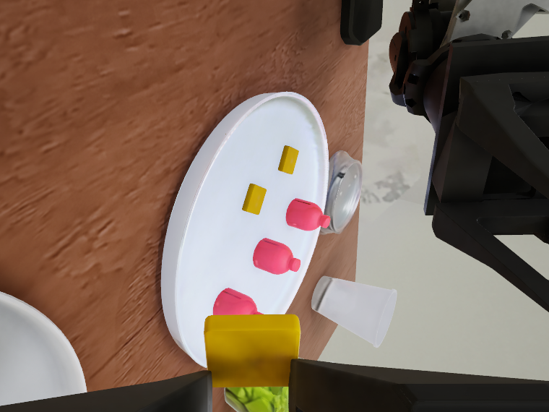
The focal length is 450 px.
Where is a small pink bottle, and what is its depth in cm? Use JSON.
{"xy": [280, 258], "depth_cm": 38.3}
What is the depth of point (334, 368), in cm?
7.0
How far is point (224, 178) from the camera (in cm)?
32.6
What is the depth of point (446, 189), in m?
0.234
